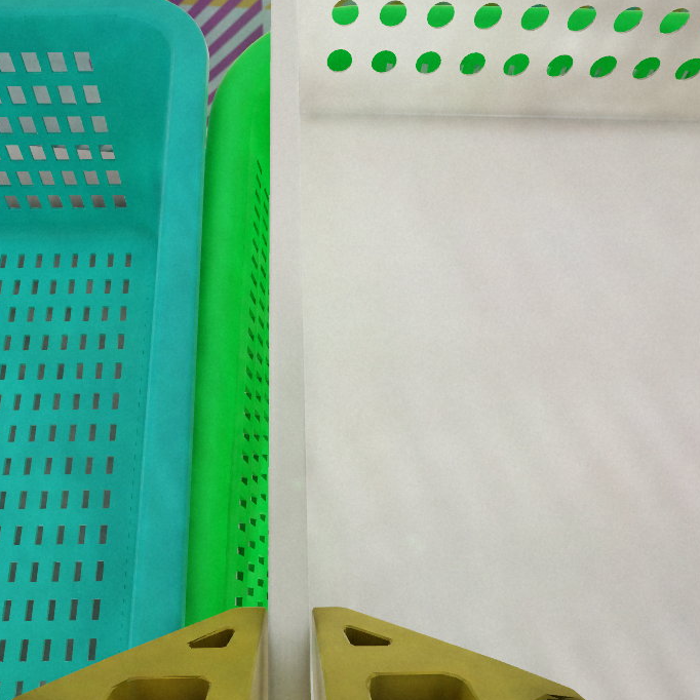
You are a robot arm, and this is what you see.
If you measured from the camera, would the teal plastic basket seen at (165,185) or the spot at (432,556) be closer? Use a full sentence. Checking the teal plastic basket seen at (165,185) against the spot at (432,556), the one with less depth is the spot at (432,556).
If you measured from the camera, would the spot at (253,276) or the spot at (541,595) be closer? Use a full sentence. Checking the spot at (253,276) against the spot at (541,595), the one with less depth is the spot at (541,595).
If you measured from the camera, would the spot at (271,107) or the spot at (465,583) be closer? Use a full sentence. Checking the spot at (271,107) against the spot at (465,583), the one with less depth is the spot at (271,107).
If you measured from the camera, would the spot at (165,640) or the spot at (654,627) be closer? Use a full sentence. Checking the spot at (165,640) against the spot at (654,627), the one with less depth is the spot at (165,640).
Distance between the spot at (432,556) and the teal plastic basket seen at (165,185) please
Use a full sentence. Measured in 3D, the distance from the spot at (432,556) to the teal plastic basket seen at (165,185) is 0.142 metres.
